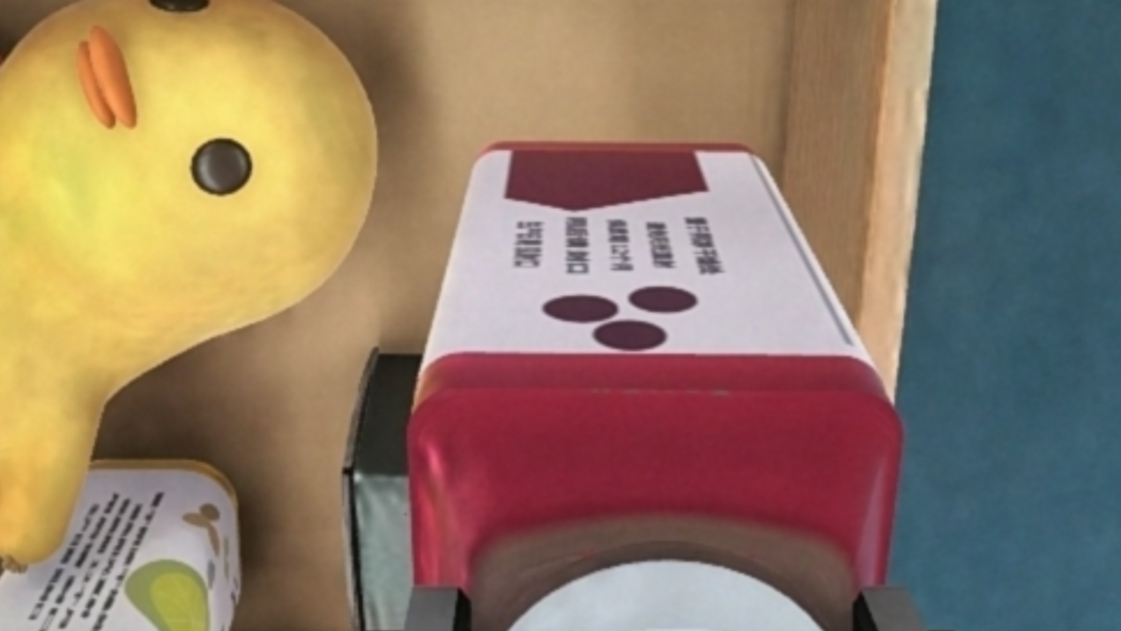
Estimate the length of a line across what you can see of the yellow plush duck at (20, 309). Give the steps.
Actual span ≈ 13.6 cm
Edge pixels: (20, 39), (20, 573)
Apparent span = 573 − 39 = 534 px
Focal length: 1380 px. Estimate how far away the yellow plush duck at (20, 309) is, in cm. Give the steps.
Distance from the camera = focal length × actual span / apparent span = 1380 × 13.6 / 534 = 35.1 cm
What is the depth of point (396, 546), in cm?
36.9
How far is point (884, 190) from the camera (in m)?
0.318
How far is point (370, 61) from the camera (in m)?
0.413
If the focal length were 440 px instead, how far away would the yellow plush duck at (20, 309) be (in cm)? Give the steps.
Distance from the camera = focal length × actual span / apparent span = 440 × 13.6 / 534 = 11.2 cm
